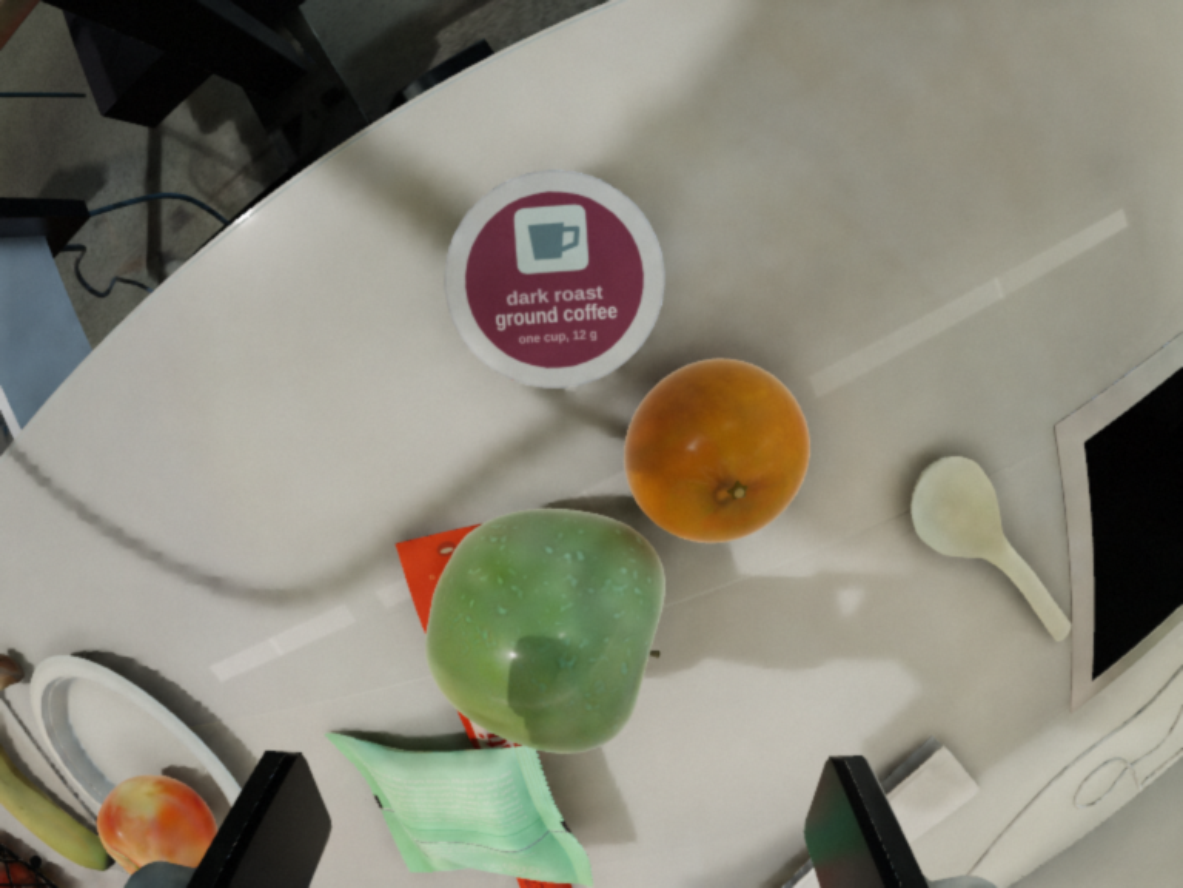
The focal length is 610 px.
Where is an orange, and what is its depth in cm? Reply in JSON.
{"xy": [723, 463], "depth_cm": 14.7}
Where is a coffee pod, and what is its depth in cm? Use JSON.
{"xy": [524, 298], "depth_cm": 13.4}
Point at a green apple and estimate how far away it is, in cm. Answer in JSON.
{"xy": [524, 674], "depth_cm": 13.9}
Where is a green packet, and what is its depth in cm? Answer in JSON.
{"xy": [453, 810], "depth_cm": 20.0}
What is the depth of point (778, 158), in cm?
16.7
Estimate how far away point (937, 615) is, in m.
0.217
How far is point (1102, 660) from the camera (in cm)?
24.2
